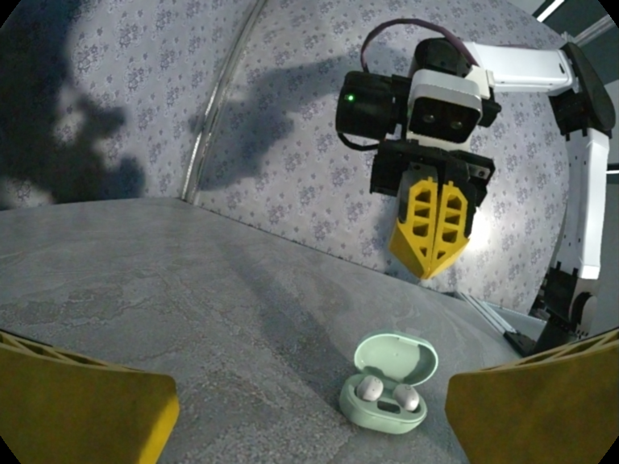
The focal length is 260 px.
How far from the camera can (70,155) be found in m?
0.26

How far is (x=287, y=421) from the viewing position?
116 millimetres

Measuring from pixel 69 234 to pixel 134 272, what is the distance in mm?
116

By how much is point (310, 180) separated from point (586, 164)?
1.747ft

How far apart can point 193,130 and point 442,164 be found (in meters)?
0.59

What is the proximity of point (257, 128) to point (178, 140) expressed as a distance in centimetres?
19.4

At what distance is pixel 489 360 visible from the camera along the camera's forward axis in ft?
0.77

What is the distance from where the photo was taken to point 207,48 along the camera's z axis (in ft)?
1.50

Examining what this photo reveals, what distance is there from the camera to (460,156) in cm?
16.9

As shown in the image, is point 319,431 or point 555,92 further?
point 555,92

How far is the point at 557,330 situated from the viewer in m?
0.21

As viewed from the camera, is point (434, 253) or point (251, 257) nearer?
point (434, 253)

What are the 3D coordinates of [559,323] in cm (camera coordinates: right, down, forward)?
(36.0, 13.2, 22.3)

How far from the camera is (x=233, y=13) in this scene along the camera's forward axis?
462 mm

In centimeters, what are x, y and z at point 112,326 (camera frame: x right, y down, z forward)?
(-13.4, 6.5, 12.9)

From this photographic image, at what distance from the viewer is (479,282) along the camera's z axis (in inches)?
21.16

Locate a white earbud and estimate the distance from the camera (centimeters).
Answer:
(371, 393), 12.8 centimeters

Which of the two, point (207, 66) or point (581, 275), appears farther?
point (207, 66)

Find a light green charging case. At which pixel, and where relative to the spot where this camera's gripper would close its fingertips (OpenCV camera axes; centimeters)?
(396,362), offset (6.1, 4.6, 10.3)
